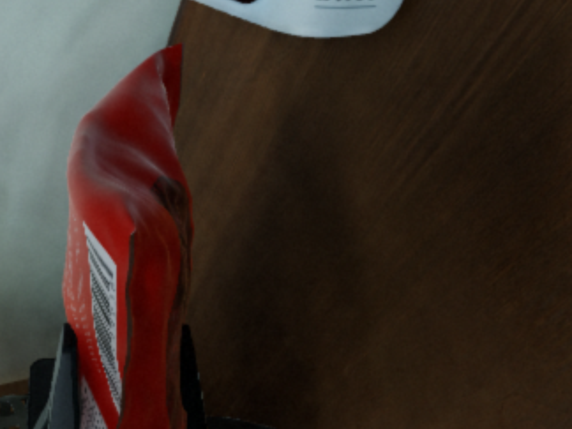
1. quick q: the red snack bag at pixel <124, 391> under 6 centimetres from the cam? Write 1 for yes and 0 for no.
0
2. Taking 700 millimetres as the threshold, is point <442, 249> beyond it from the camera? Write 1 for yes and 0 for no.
0
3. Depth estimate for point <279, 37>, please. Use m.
0.484
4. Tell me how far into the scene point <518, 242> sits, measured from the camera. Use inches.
14.2
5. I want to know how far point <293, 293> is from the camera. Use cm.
50.3
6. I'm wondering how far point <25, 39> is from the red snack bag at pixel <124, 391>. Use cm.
47.2
